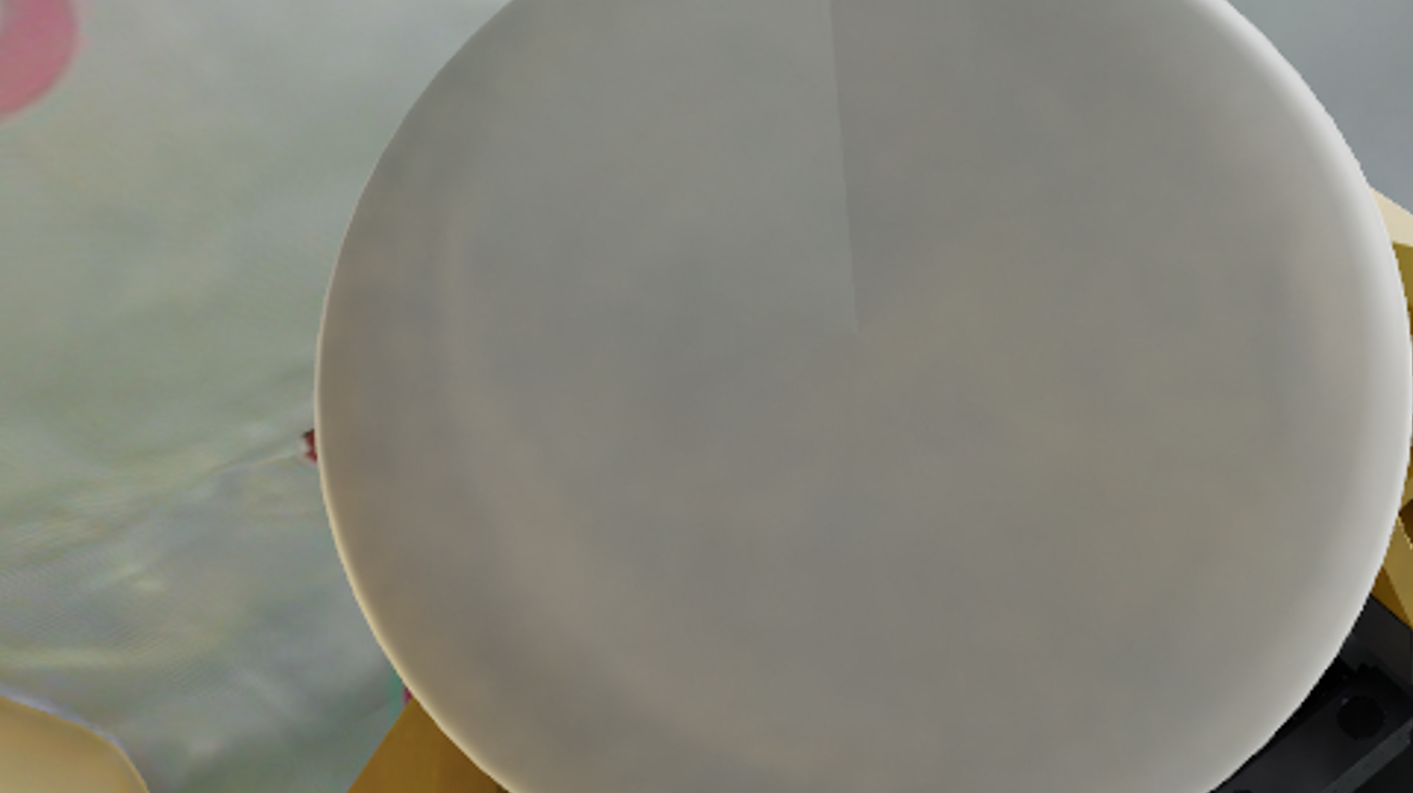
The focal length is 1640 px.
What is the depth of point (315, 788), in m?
0.659
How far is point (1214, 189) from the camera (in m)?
0.126
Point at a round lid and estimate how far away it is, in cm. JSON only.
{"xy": [856, 192], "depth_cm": 12.8}
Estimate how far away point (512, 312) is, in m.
0.126
